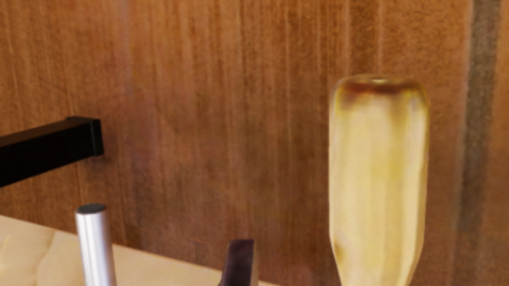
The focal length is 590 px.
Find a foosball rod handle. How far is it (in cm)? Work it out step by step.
Position in the image: (382, 257)
Endpoints: (329, 205), (425, 205)
Span in the image = 425 - 329 = 96 px
Physical span ≈ 3.5 cm
Distance from the camera = focal length × physical span / span in the image = 590 × 3.5 / 96 = 21.5 cm
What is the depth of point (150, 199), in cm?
140.9
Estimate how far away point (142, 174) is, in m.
1.397
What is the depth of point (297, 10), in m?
1.095
